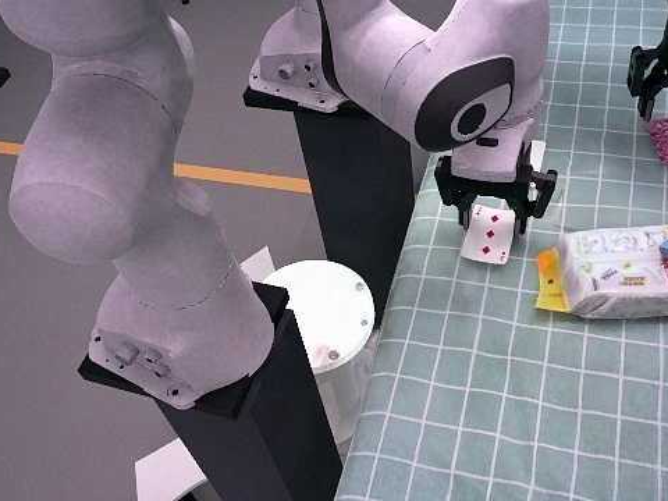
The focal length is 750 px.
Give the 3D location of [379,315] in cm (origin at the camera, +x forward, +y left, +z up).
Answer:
(154.7, -9.3, -13.4)

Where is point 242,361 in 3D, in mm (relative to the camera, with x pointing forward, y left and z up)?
(823, 101, -122)

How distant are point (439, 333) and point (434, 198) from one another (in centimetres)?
20.8

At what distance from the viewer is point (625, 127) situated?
3.351ft

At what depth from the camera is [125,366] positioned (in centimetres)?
85.8

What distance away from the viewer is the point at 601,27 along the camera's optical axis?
116.2 cm

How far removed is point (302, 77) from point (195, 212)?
1.674ft

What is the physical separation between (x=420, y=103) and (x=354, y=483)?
0.383m

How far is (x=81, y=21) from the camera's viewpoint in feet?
1.570

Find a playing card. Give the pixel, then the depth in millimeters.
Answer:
(487, 240), 915 millimeters

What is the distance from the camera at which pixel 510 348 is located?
83.1 centimetres

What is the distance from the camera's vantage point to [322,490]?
1169 millimetres

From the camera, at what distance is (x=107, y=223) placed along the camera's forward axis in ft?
1.756

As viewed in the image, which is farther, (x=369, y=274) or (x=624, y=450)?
(x=369, y=274)

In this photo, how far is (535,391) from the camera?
2.606 ft

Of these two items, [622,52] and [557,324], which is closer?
[557,324]

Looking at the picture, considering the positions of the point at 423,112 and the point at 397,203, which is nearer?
the point at 423,112

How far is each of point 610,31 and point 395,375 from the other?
2.216ft
